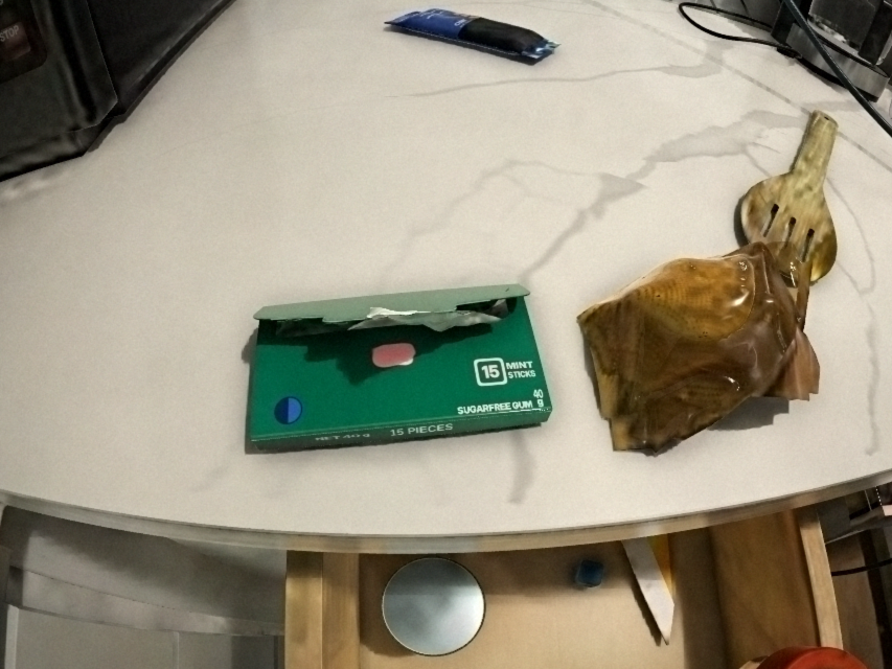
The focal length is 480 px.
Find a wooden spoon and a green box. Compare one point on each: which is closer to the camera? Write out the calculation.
Wooden spoon: at (807, 209), depth ≈ 22.2 cm
Green box: at (352, 377), depth ≈ 13.8 cm
Comparison: 13.8 < 22.2
Closer to the camera: green box
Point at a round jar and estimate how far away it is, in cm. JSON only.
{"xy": [434, 613], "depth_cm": 22.9}
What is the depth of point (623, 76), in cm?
30.7
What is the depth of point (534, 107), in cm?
26.3
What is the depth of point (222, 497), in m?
0.127
